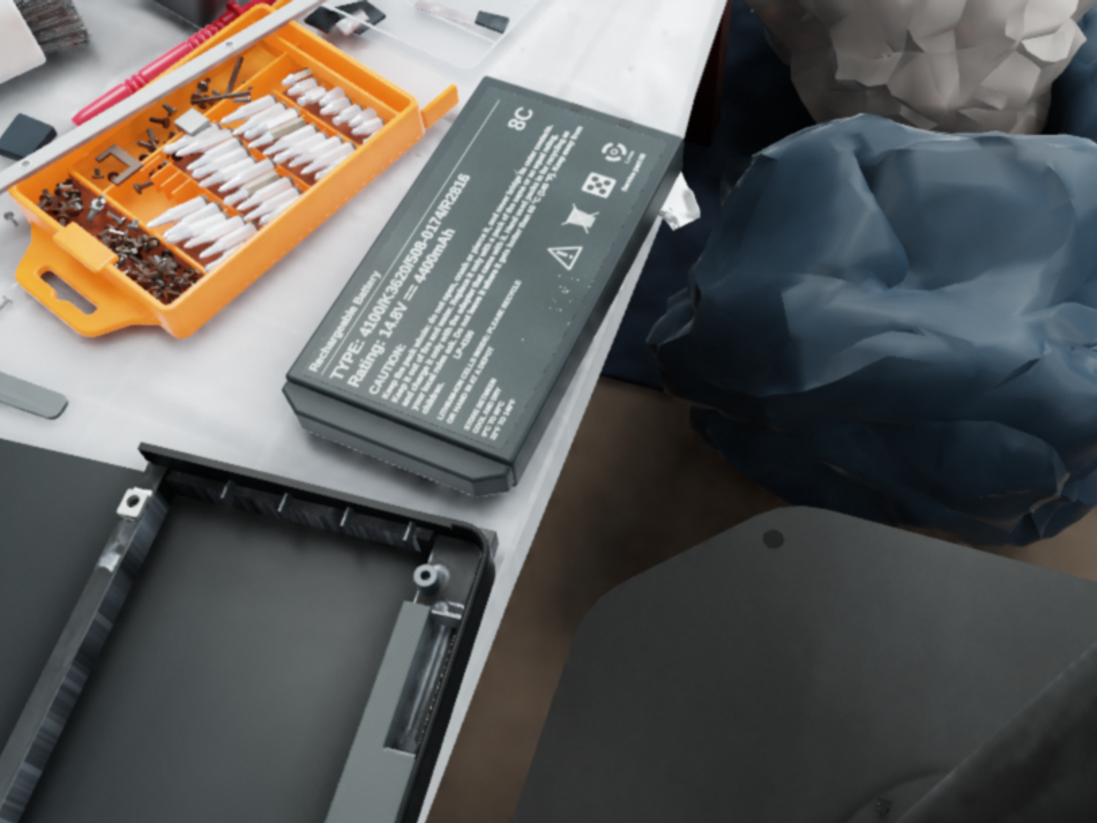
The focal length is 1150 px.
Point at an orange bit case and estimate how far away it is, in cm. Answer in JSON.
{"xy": [224, 157], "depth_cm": 40.3}
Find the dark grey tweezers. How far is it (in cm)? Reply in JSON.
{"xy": [16, 397], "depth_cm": 36.5}
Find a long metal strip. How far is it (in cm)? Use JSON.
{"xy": [123, 107], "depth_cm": 40.5}
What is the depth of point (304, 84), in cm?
42.2
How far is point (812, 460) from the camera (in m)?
1.02
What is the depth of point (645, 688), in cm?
67.2
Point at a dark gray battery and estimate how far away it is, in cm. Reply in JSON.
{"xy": [516, 167], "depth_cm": 39.1}
